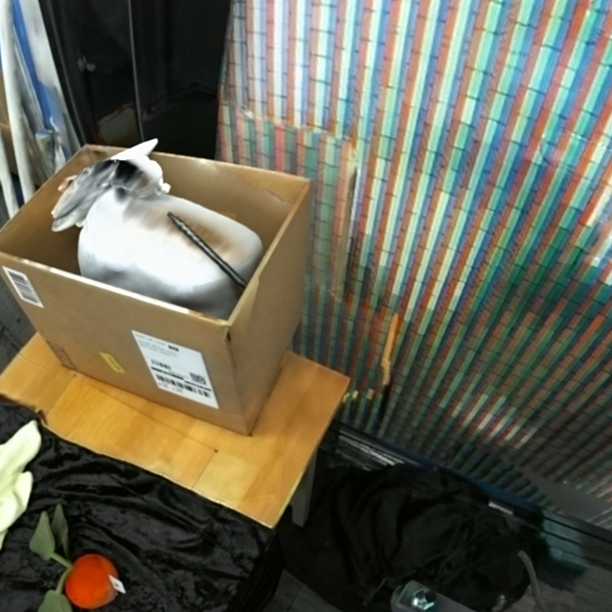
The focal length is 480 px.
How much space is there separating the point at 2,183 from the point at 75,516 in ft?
3.145

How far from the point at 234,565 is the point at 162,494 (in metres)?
0.158

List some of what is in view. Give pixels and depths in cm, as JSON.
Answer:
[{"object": "orange plushie", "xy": [86, 584], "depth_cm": 52.0}]

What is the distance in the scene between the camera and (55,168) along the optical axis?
136.5 cm

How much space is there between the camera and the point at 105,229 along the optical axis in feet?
1.845

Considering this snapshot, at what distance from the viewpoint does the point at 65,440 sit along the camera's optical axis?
0.722 m

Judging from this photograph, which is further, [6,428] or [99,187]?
[6,428]

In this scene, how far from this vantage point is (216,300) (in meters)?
0.598

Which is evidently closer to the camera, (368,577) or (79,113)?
(79,113)

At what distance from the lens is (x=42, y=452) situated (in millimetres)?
704

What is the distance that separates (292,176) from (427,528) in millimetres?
1300

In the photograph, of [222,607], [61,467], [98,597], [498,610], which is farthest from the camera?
[498,610]

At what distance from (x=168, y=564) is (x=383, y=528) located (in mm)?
1043

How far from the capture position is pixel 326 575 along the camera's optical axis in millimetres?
1346

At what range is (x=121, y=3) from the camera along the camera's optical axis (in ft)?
2.252

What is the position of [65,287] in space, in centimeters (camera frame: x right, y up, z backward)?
(-30.6, 2.7, -56.4)

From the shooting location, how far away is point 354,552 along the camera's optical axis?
1.418 metres

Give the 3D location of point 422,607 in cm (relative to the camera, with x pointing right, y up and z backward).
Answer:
(8.4, -21.5, -29.3)
